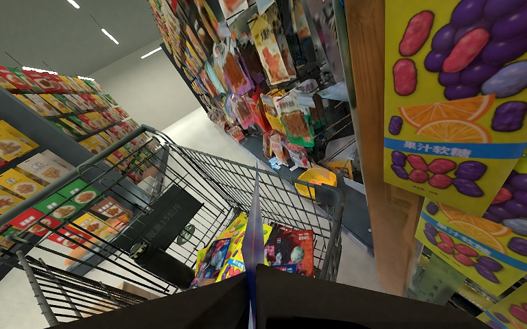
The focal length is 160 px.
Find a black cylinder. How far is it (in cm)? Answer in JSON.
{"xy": [182, 277], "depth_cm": 55.4}
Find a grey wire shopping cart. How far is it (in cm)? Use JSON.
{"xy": [183, 205], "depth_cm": 65.9}
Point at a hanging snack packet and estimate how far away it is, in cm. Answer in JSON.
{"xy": [266, 51], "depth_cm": 66.9}
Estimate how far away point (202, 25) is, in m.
1.08
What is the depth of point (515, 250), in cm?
16.2
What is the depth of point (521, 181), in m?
0.14
